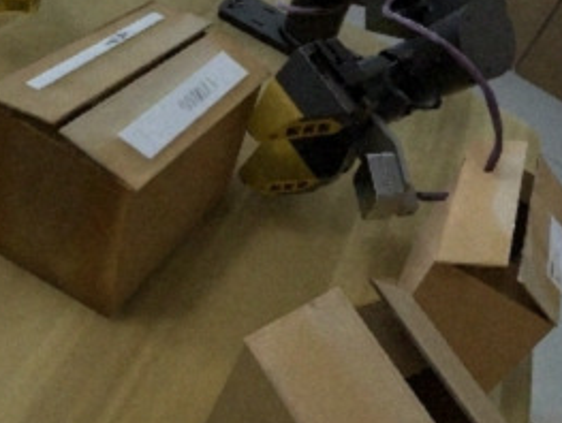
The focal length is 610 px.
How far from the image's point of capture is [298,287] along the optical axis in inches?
19.67

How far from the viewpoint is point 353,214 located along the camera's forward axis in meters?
0.59

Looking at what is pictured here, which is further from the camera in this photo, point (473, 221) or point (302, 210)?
point (302, 210)

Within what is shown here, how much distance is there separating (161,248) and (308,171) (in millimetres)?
149

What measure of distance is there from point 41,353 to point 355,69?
298 mm

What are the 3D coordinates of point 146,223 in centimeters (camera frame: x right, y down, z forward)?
(-8.1, 1.0, 39.7)

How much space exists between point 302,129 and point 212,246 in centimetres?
11.9

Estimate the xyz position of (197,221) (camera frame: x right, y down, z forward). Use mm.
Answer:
(-65, 10, 515)

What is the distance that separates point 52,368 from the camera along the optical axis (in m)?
0.39

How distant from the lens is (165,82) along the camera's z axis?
1.350 feet

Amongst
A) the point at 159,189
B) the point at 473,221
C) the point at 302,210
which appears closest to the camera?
the point at 159,189

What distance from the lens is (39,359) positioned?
0.39m

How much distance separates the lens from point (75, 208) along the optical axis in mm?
373

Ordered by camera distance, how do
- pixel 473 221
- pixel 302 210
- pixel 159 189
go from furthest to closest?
1. pixel 302 210
2. pixel 473 221
3. pixel 159 189

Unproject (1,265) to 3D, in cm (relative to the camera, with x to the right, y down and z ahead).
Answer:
(-18.2, 3.9, 43.0)

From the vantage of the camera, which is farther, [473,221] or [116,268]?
[473,221]

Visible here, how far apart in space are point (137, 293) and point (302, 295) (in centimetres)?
12.8

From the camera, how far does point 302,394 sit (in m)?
0.27

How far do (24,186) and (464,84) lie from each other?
32.0cm

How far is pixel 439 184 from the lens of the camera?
0.68m

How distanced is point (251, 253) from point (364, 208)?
0.10 m

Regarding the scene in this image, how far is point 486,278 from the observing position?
1.306 ft
